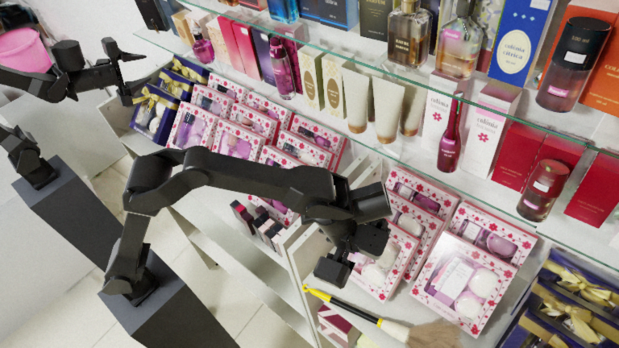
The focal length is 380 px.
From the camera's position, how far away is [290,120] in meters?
1.161

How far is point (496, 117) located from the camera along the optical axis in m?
0.635

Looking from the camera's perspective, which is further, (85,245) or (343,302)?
(85,245)

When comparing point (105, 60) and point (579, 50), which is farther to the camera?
point (105, 60)

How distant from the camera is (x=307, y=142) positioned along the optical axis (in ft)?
3.427

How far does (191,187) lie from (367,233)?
0.315 m

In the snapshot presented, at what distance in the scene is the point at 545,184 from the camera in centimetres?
59.8

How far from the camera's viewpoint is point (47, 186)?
106.6 cm

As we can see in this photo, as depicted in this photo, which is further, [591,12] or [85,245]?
[85,245]

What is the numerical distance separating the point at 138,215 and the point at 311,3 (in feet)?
1.701

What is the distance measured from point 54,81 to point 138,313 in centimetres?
61.2

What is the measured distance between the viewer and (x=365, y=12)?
0.695 metres

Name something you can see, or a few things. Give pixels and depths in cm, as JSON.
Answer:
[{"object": "duster", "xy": [452, 331], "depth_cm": 77.8}, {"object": "clear perfume bottle", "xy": [454, 35], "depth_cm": 57.2}, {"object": "glass shelf", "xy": [492, 196], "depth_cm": 71.5}]

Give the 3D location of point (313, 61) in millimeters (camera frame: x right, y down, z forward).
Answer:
(10, -244, 835)

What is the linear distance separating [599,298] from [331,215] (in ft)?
1.800

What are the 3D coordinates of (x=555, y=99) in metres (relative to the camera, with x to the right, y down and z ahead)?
(0.338, -0.102, 0.528)

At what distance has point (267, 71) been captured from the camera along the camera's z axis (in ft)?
3.268

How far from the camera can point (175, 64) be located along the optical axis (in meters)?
1.372
